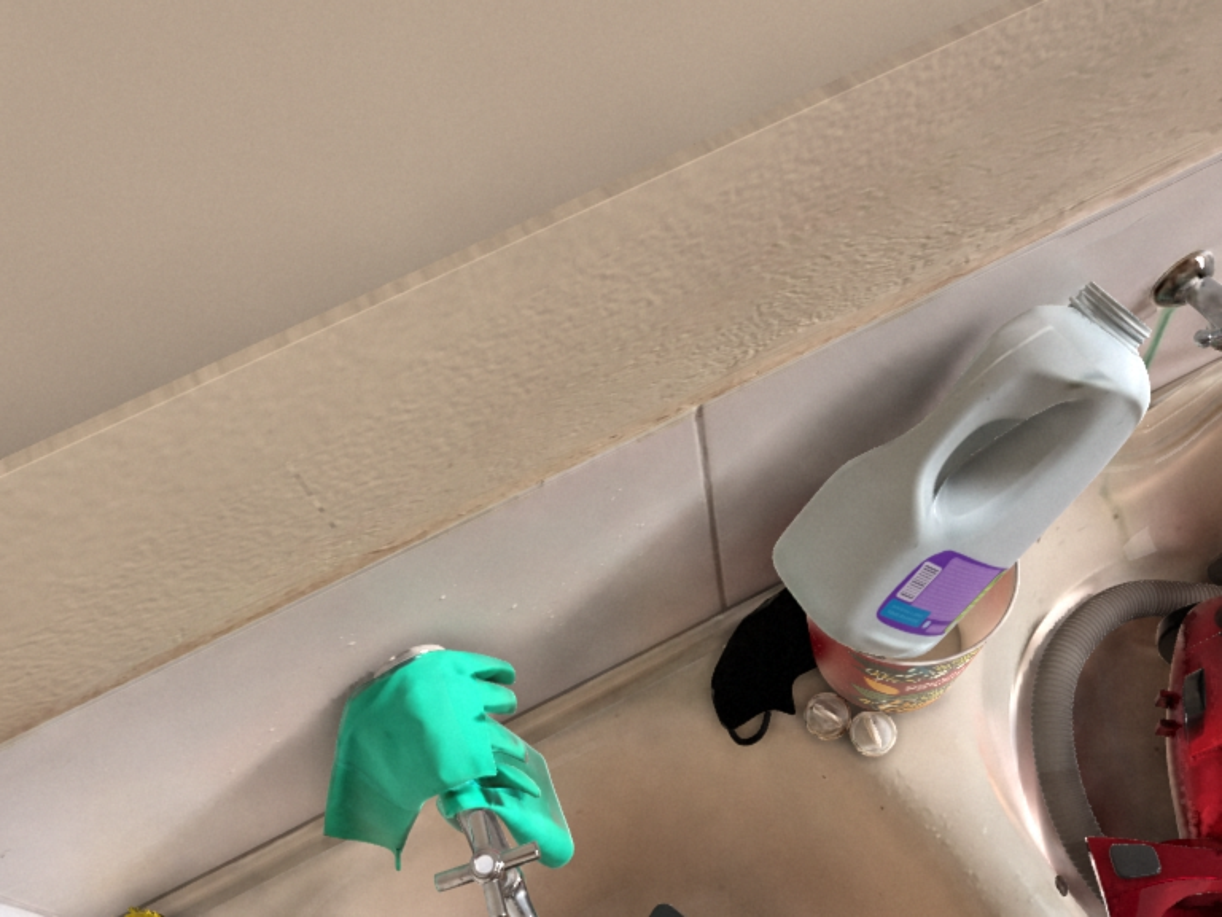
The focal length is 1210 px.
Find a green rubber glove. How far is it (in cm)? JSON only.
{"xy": [417, 758], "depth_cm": 80.3}
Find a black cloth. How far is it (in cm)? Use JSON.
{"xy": [745, 683], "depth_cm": 102.3}
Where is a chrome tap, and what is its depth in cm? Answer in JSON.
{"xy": [1192, 268], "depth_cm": 90.2}
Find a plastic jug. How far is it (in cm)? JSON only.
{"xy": [895, 556], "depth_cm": 79.3}
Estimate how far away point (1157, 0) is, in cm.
65.4
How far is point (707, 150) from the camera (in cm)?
59.2
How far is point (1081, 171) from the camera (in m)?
0.75
